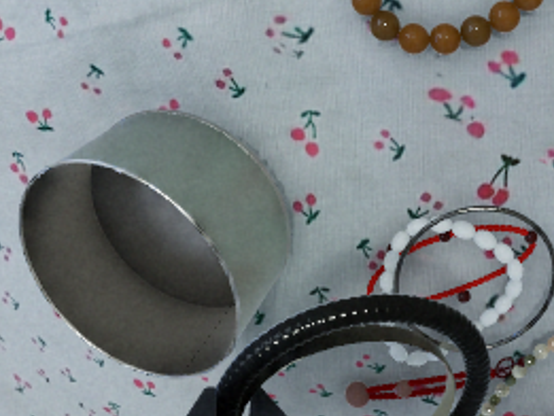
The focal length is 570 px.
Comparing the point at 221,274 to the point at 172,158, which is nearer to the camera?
the point at 172,158

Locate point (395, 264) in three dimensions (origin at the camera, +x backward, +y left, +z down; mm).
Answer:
(-223, -47, 23)

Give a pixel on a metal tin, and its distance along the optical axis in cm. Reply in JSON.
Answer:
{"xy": [115, 215], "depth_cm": 26.0}

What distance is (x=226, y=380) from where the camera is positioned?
0.142 meters

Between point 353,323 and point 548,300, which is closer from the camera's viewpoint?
point 353,323

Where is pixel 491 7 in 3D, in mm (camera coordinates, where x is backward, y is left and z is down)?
(-166, -71, -61)

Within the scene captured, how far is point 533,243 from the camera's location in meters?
0.202

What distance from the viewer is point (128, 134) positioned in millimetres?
201

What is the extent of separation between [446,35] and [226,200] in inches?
3.62

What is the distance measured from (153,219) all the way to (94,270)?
0.039 metres

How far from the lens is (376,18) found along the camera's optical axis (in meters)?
0.176

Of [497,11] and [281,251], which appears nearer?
[497,11]

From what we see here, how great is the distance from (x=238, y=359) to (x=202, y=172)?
0.075 m

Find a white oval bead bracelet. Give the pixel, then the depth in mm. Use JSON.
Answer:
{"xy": [470, 230], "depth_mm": 206}

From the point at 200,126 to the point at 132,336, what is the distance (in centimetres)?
10.2

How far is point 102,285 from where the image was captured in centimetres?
25.7

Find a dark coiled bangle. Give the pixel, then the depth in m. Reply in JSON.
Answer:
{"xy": [444, 325], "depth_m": 0.140}

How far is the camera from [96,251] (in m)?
0.261

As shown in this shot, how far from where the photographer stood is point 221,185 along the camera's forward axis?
19.6cm

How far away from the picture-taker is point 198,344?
0.785 ft
